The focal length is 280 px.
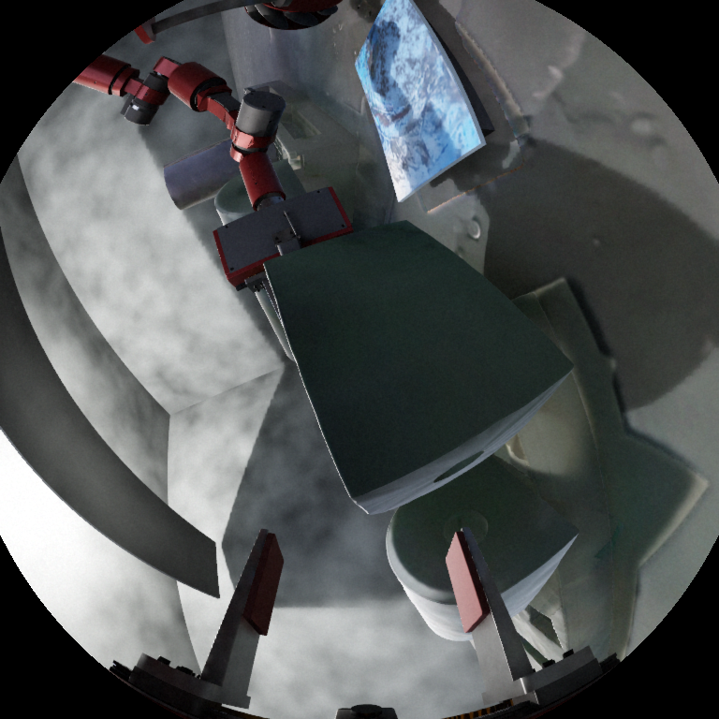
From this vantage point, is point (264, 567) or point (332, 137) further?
point (332, 137)

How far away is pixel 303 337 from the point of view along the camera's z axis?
0.175 meters

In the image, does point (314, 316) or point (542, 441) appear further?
point (542, 441)

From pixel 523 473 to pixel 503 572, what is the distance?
10.6cm

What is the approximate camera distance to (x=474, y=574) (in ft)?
0.242

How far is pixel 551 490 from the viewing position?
0.717ft

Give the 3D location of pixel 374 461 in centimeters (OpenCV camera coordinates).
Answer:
(0.7, 4.8, 12.4)

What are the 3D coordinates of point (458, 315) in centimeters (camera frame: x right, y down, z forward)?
(6.7, -3.0, 17.6)

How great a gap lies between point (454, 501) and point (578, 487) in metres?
0.154

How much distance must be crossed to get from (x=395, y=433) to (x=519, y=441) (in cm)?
17.4

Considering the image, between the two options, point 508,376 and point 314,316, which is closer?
point 508,376

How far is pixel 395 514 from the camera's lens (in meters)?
0.265

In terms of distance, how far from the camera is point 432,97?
19.7 centimetres

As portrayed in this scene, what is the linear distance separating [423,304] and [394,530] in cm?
22.4

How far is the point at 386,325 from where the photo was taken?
17.6 cm

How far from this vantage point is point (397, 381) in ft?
0.490

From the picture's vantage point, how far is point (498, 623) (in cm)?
5.1
